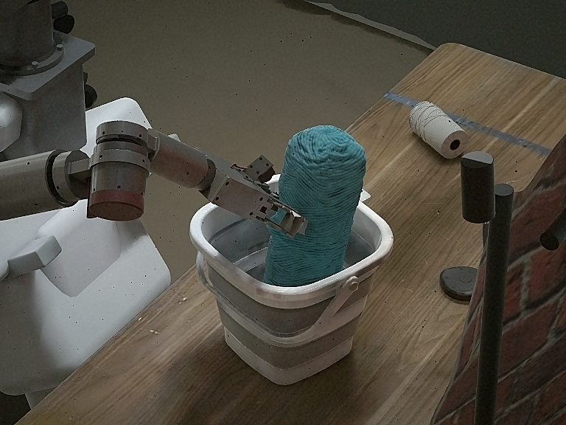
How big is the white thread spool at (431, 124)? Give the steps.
True size ~ 11.1 cm
Edge pixels: (413, 107), (462, 152)
Apparent size = sqrt((462 - 413)**2 + (152 - 107)**2) = 67 px
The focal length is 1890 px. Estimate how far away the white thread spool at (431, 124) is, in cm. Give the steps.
Distance from the camera = focal length * true size / apparent size = 1890 * 11.1 / 67 = 313.1 cm
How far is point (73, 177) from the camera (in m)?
2.295
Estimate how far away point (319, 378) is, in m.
2.608
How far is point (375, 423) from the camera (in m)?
2.535
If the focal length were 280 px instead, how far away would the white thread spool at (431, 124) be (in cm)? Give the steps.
Distance from the camera = focal length * true size / apparent size = 280 * 11.1 / 67 = 46.4 cm
